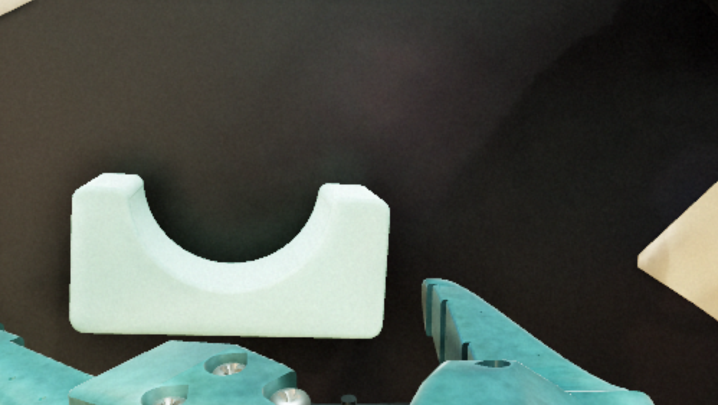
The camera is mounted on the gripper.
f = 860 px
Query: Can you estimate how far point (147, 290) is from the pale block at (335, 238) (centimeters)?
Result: 3.8 centimetres
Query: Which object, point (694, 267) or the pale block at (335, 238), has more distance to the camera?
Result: point (694, 267)
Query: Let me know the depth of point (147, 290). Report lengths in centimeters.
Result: 16.8 centimetres
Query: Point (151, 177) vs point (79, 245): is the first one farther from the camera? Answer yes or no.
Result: yes
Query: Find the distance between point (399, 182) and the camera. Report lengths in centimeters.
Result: 20.1 centimetres
